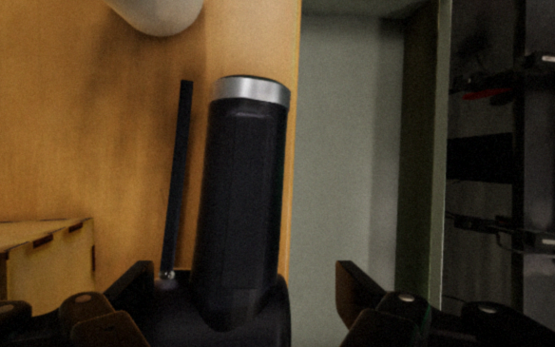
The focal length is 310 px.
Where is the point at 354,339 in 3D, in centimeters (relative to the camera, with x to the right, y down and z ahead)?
(1.5, 3.2, 6.5)

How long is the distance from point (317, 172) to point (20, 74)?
363 mm

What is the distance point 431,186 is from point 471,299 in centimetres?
114.6

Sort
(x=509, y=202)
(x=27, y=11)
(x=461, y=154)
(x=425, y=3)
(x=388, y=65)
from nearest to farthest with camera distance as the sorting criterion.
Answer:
1. (x=27, y=11)
2. (x=425, y=3)
3. (x=388, y=65)
4. (x=461, y=154)
5. (x=509, y=202)

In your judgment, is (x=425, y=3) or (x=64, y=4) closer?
(x=64, y=4)

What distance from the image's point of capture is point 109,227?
0.19 metres

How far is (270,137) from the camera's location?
6.30 inches

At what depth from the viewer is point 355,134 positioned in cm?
46.6

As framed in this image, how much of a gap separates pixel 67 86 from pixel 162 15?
8.3 cm

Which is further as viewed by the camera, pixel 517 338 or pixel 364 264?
pixel 364 264

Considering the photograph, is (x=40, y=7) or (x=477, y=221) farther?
(x=477, y=221)

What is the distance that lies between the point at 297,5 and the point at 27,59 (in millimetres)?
180

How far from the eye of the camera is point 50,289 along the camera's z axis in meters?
0.14

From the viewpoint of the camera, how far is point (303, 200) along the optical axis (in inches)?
18.06

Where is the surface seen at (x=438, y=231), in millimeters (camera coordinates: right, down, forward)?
(192, 69, 405)

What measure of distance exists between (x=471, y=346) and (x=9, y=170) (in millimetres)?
244

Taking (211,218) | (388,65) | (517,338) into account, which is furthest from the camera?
(388,65)

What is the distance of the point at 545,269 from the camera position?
0.48 metres

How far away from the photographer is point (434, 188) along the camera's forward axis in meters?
0.40

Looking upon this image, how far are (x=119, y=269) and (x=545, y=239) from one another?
48.4 centimetres

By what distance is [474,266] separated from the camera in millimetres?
1296

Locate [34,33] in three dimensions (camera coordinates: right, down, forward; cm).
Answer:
(-15.7, -9.0, 18.0)

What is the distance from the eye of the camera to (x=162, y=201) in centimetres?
19.6
